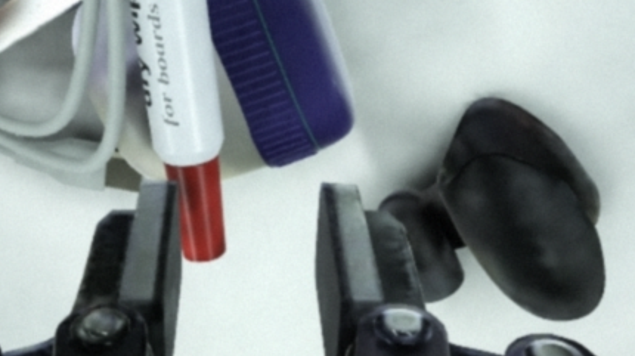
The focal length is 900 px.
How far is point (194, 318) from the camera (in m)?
0.339
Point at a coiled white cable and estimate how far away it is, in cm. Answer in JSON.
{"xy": [93, 164], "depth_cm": 26.3}
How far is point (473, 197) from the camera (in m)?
0.256
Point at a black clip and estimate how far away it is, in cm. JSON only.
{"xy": [550, 256], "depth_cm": 26.1}
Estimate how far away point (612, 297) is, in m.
0.316
